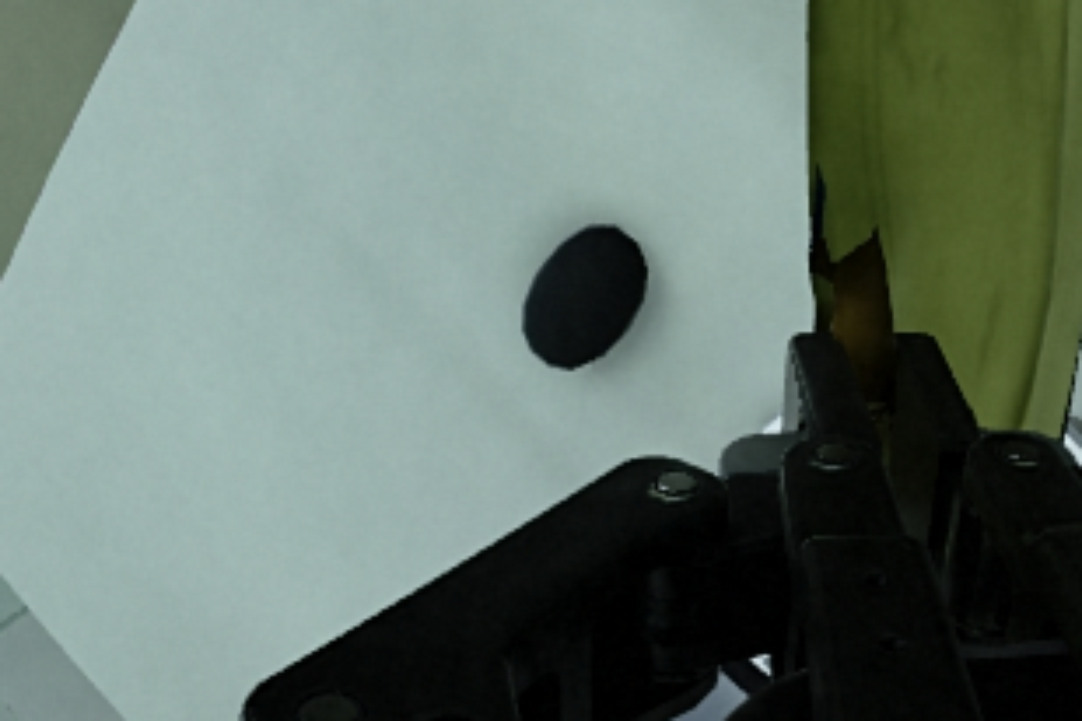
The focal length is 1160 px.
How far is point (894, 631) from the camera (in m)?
0.09
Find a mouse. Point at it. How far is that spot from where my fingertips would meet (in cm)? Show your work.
Where the fingertips would meet: at (854, 391), depth ≈ 17.2 cm
Mouse: at (590, 313), depth ≈ 59.9 cm
Forward = object depth - fingertip depth = 59.9 - 17.2 = 42.7 cm
Right of the fingertips ≈ -6.2 cm
Down from the fingertips ≈ 0.7 cm
Distance = √(forward² + right² + down²) = √(42.7² + (-6.2)² + 0.7²) = 43.2 cm
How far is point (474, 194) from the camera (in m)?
0.64
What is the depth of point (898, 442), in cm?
15.8
